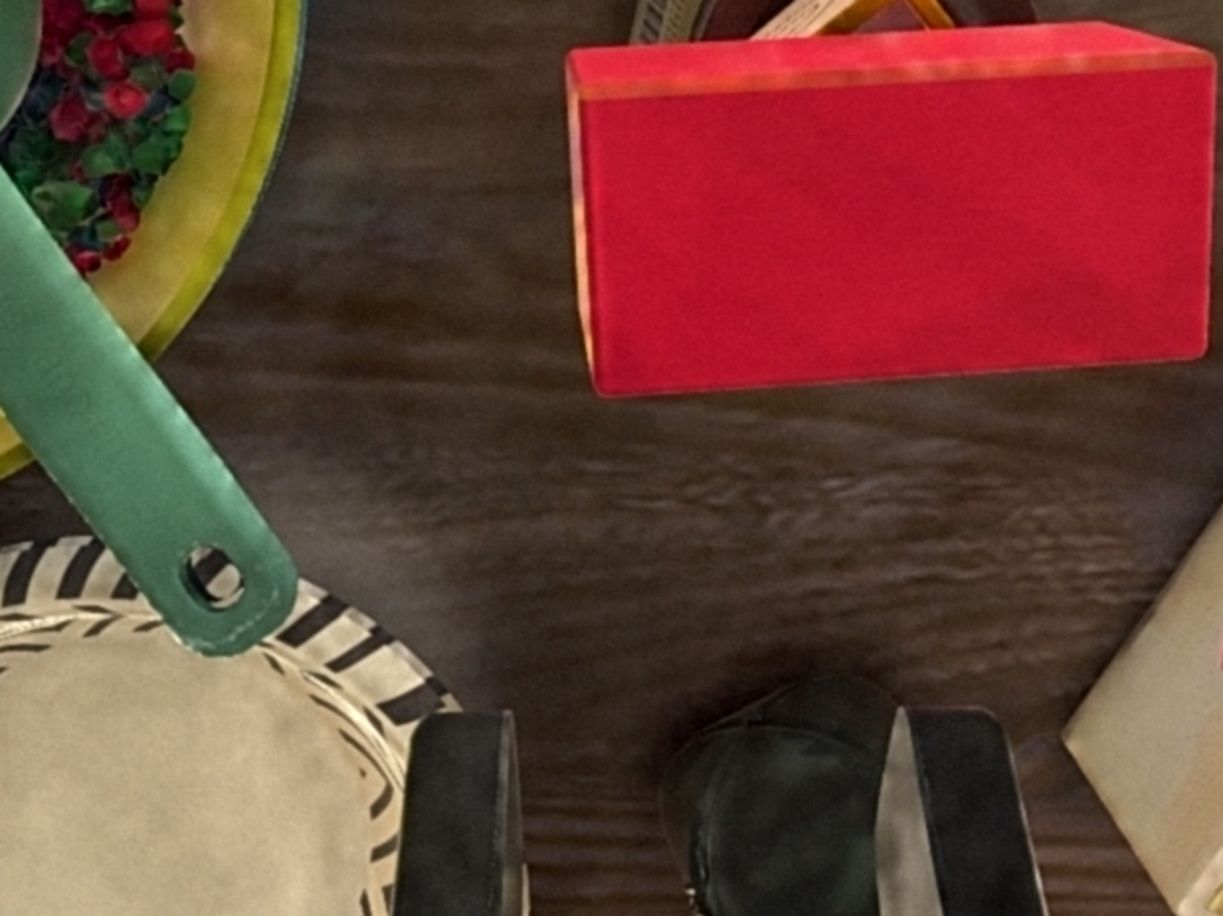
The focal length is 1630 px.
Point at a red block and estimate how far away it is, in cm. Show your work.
Pixel: (733, 165)
Opposite edges: (573, 224), (1210, 190)
Size in the image = √((1210 - 573)² + (224 - 190)²) = 638 px
Physical size ≈ 5.9 cm
Depth = focal length · physical size / size in the image = 1630 · 5.9 / 638 = 15.1 cm
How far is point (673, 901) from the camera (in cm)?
35.2
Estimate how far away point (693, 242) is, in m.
0.148
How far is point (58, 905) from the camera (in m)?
0.335
